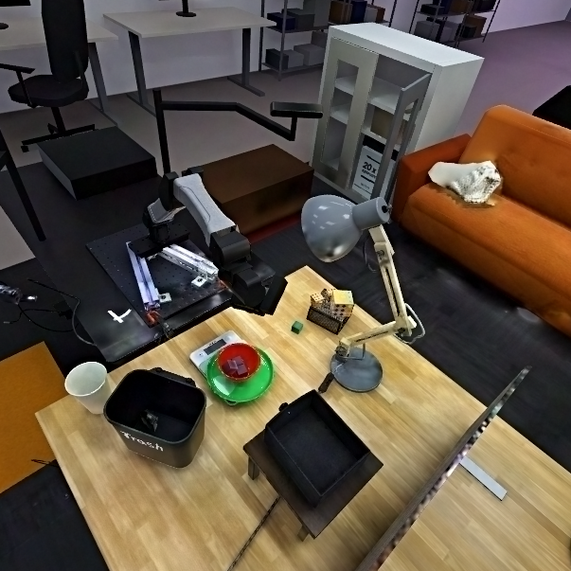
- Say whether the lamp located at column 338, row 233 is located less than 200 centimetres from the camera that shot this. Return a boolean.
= true
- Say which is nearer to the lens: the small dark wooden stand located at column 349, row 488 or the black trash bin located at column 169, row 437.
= small dark wooden stand
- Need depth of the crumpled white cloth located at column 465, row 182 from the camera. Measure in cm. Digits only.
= 242.2
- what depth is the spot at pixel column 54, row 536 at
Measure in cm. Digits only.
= 134.9
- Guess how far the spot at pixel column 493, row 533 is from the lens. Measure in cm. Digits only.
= 83.3
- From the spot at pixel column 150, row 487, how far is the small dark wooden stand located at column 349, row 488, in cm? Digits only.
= 42.8
